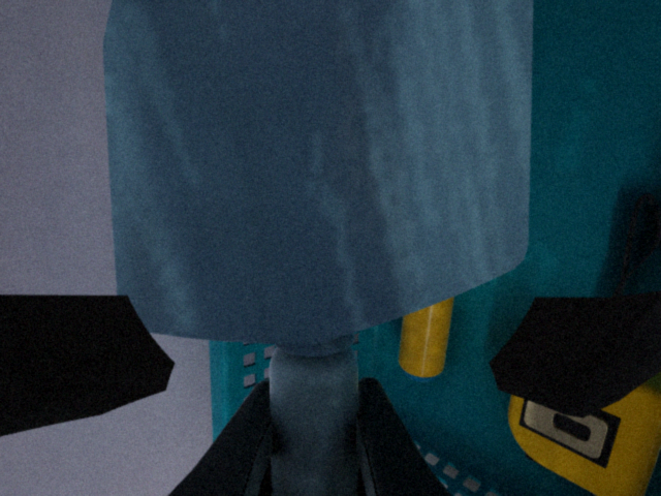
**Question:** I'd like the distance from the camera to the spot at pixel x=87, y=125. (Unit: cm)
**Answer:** Close to 20.8 centimetres.

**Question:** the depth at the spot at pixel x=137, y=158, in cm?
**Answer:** About 7.5 centimetres from the camera.

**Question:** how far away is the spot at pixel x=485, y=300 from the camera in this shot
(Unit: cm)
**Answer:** Maybe 23.4 centimetres.

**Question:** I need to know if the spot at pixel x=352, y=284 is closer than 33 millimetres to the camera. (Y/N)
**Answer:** N.

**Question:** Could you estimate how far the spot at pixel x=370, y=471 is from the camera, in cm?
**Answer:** About 7.1 centimetres from the camera.

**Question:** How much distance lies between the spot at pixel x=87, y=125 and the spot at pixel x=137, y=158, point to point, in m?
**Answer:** About 0.160 metres.

